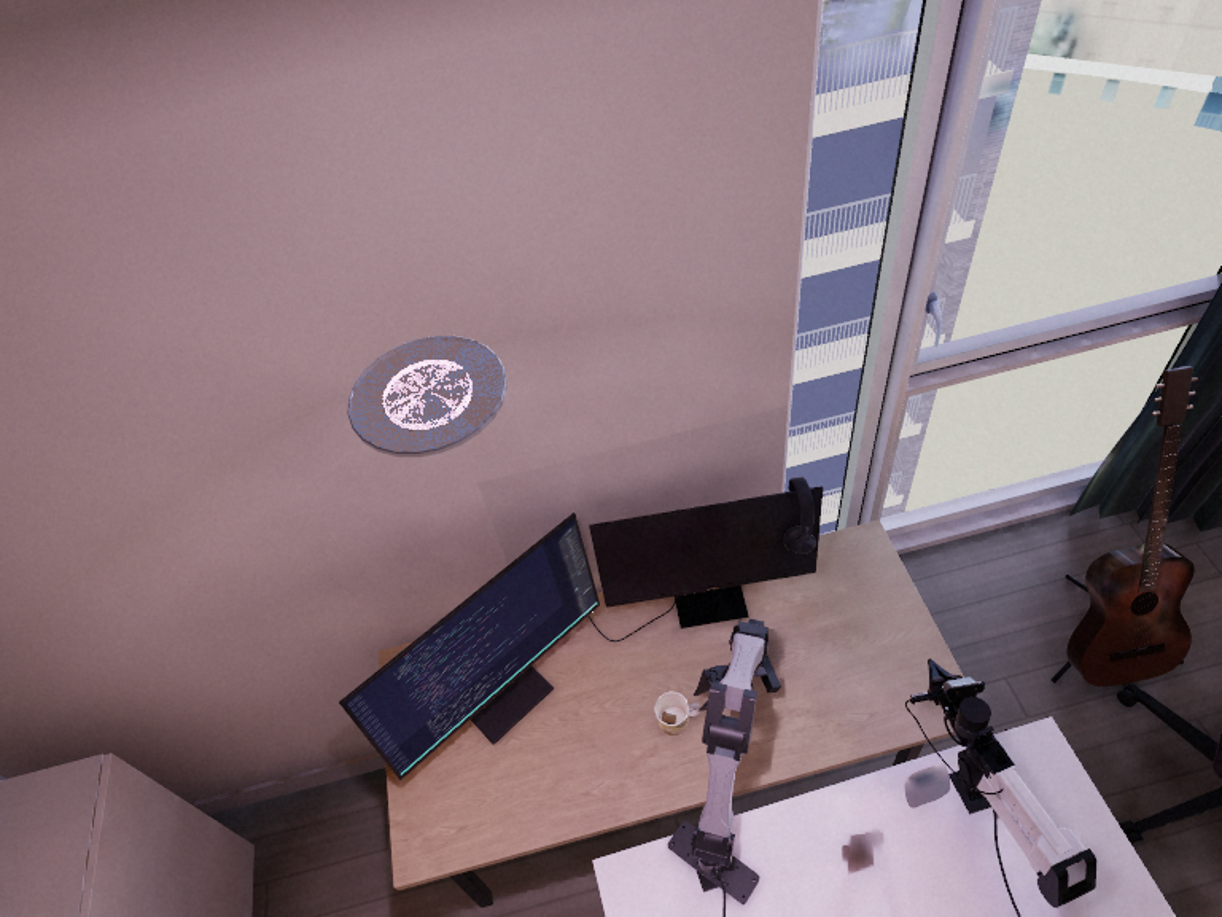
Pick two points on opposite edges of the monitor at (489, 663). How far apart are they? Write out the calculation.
Physical span ≈ 60.9 cm
Endpoints: (378, 753), (593, 580)
Span in pixels = √((593 − 378)² + (753 − 580)²) = 276 px
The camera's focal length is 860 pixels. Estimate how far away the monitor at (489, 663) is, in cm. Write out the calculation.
Depth = focal length × physical span / span in pixels = 860 × 60.9 / 276 = 189.8 cm
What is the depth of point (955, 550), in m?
3.123
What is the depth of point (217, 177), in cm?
125.1
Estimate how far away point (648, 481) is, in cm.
203.2
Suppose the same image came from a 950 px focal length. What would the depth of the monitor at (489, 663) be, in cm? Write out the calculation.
Depth = focal length × physical span / span in pixels = 950 × 60.9 / 276 = 209.6 cm
